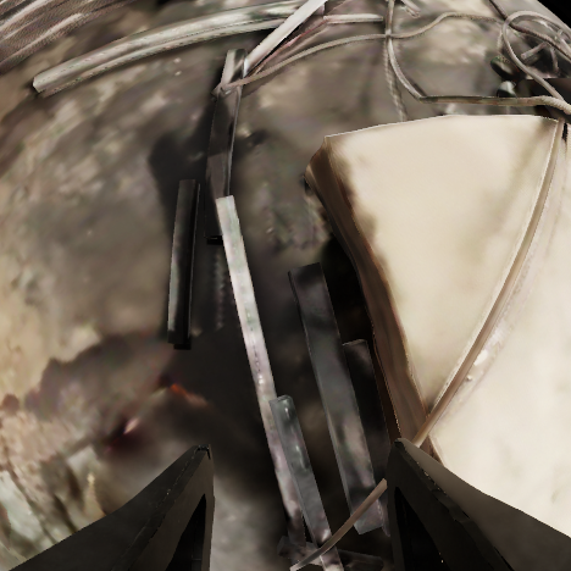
Operator: Would the gripper still be short of the long curved cord at (406, 83) after advancing 14 centimetres in the direction it points?
(1) No (2) Yes
Robot: (2) Yes
Operator: Give the two-axis move, ignoring depth, that centers the gripper on the long curved cord at (406, 83).
(1) left by 11.3 centimetres, up by 16.8 centimetres (2) right by 11.3 centimetres, up by 16.8 centimetres (3) right by 11.3 centimetres, down by 16.8 centimetres (4) left by 11.3 centimetres, down by 16.8 centimetres
Robot: (2) right by 11.3 centimetres, up by 16.8 centimetres
Operator: How much approach distance remains between the fingertips and the grey metal channel bar at (109, 53)?
(1) 84.9 centimetres (2) 30.2 centimetres (3) 142.2 centimetres (4) 50.7 centimetres
Robot: (2) 30.2 centimetres
Operator: Tell me the sideways offset of the grey metal channel bar at (109, 53) relative to the end effector.
(1) right by 19.3 centimetres (2) left by 19.3 centimetres
Robot: (2) left by 19.3 centimetres
Operator: What's the distance to the surface at (491, 404) from the camera position?
(1) 8.7 centimetres (2) 17.8 centimetres
Robot: (2) 17.8 centimetres
Operator: Straight-line distance, gripper fingertips to the thin cord at (237, 83)?
(1) 32.7 centimetres (2) 15.9 centimetres
Robot: (1) 32.7 centimetres
Operator: Please tell me if, in the camera image, the end effector must shift up or down to be aimed at the grey metal channel bar at (109, 53).
(1) up (2) down
Robot: (1) up
